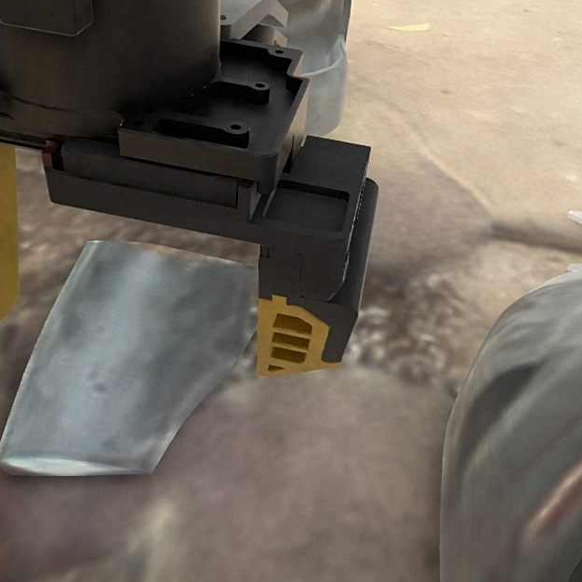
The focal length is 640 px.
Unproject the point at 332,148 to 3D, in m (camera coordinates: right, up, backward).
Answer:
(0.012, 0.042, -0.189)

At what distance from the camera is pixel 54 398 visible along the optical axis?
19.8 cm

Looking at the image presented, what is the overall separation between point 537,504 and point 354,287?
0.215 feet

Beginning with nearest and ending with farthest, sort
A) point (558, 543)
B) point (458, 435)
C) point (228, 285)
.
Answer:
point (558, 543) < point (458, 435) < point (228, 285)

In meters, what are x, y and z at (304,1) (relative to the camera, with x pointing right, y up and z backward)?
(0.009, 0.204, -0.448)

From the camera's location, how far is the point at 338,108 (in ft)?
0.970

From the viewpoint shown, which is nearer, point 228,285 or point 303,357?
point 303,357

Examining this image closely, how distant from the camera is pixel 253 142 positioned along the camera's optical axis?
0.468 feet

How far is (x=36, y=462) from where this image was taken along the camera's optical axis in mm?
184

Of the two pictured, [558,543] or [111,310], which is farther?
[111,310]

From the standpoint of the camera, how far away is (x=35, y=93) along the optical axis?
0.137 metres

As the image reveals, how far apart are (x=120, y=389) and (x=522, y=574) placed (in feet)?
0.444

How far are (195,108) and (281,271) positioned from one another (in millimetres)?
44

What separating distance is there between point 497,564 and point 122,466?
0.114 m

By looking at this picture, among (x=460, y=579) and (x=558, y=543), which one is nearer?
(x=558, y=543)

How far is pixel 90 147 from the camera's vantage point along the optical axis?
0.141 meters

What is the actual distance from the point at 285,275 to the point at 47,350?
109 millimetres

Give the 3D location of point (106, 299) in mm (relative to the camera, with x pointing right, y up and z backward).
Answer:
(-67, -3, -232)

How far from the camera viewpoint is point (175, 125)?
13.9 centimetres

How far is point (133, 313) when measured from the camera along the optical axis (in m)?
0.228

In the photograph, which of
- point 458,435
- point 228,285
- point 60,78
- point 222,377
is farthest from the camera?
point 228,285

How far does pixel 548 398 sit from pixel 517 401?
11mm

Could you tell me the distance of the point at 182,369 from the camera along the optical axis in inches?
8.61
